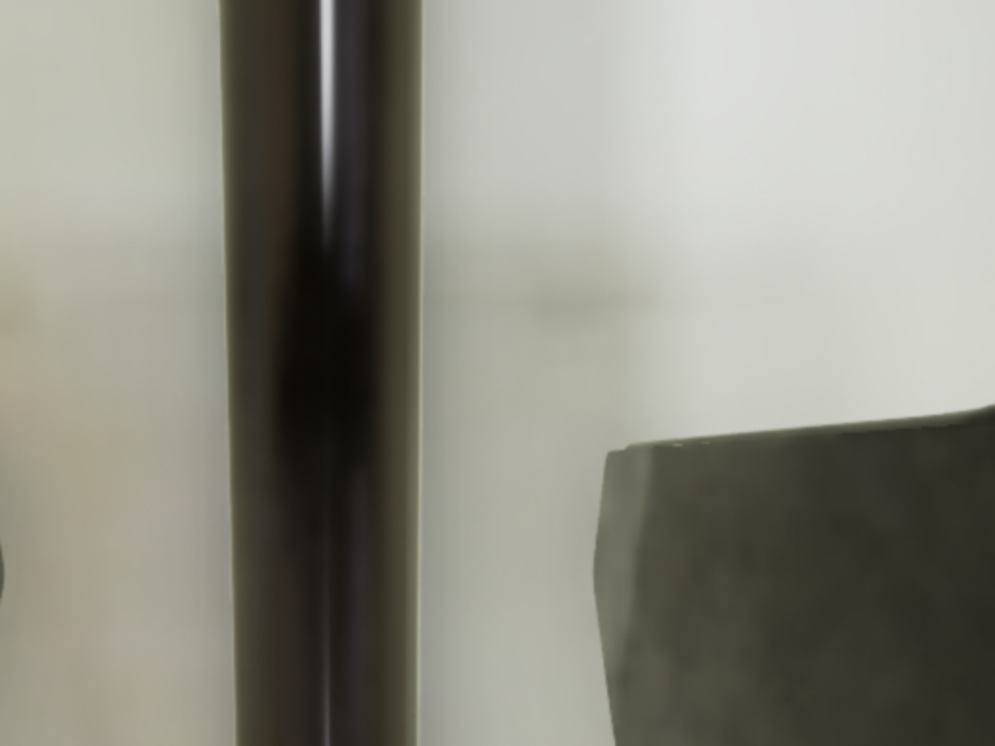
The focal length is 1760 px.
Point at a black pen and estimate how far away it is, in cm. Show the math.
Pixel: (312, 334)
Edges: (223, 313), (422, 313)
Span in pixels = 422 − 223 = 199 px
Real span ≈ 1.5 cm
Distance from the camera = focal length × real span ÷ span in pixels = 1760 × 1.5 ÷ 199 = 13.3 cm
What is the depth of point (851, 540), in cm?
6.1
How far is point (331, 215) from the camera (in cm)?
12.3
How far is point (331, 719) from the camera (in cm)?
13.3
